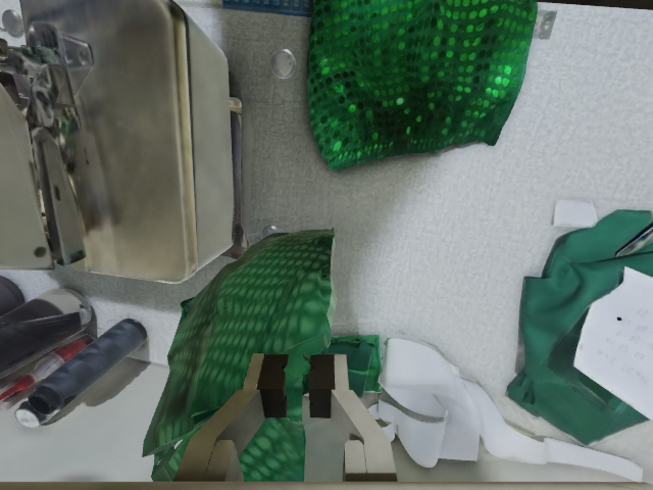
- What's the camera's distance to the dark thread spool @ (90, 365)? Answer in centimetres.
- 34.3 cm
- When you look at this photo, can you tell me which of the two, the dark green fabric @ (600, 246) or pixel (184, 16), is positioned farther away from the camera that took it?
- the dark green fabric @ (600, 246)
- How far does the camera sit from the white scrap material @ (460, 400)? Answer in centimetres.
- 34.4 cm
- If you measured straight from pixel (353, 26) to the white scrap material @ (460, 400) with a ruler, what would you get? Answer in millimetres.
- 424 mm
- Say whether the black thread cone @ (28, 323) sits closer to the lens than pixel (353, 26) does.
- no
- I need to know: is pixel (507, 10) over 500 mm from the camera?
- no
